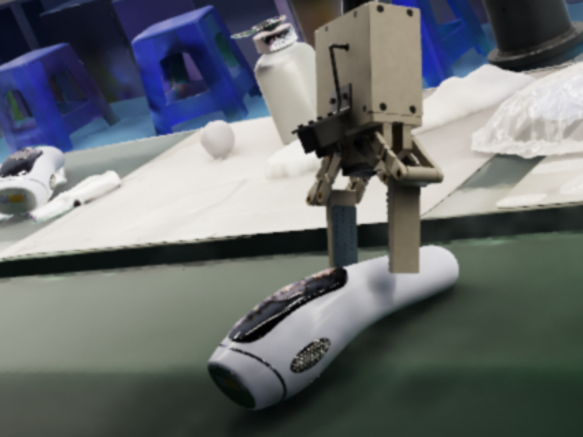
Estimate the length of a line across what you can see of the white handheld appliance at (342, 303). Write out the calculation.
True span ≈ 17.9 cm
Opposite edges: (219, 389), (426, 245)
Span in the image = √((426 − 219)² + (389 − 245)²) = 252 px
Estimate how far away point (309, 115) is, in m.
1.329
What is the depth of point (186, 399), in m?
0.870
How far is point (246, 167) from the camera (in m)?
1.322
